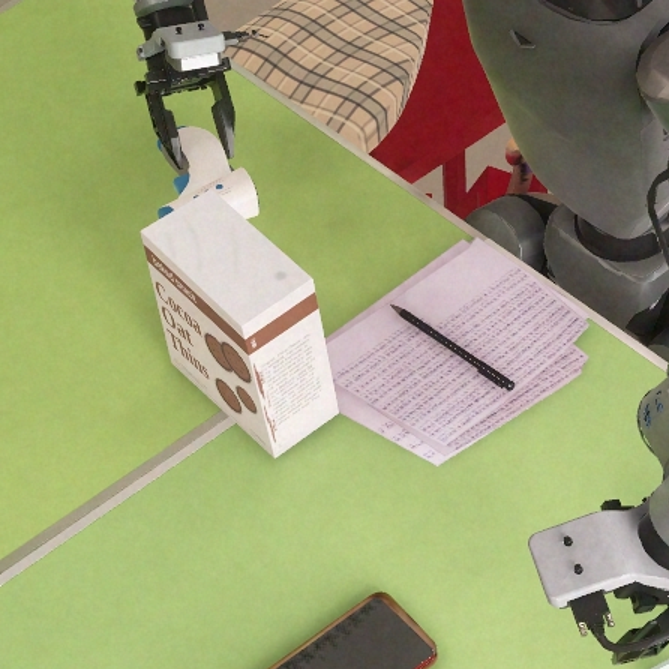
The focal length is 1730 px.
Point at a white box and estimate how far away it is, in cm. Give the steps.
Position in the image: (264, 342)
Edge pixels: (143, 229), (338, 410)
Size in the image = sqrt((338 - 143)**2 + (410 - 229)**2) = 266 px
Physical size ~ 22.3 cm
Depth = focal length * physical size / size in the image = 1730 * 22.3 / 266 = 145.0 cm
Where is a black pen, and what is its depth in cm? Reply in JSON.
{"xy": [408, 317], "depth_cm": 152.7}
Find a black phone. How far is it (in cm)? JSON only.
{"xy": [378, 626], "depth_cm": 131.4}
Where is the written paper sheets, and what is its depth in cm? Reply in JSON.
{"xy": [410, 386], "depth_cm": 148.4}
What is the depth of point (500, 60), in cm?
138.3
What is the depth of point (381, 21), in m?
2.119
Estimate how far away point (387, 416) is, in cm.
146.5
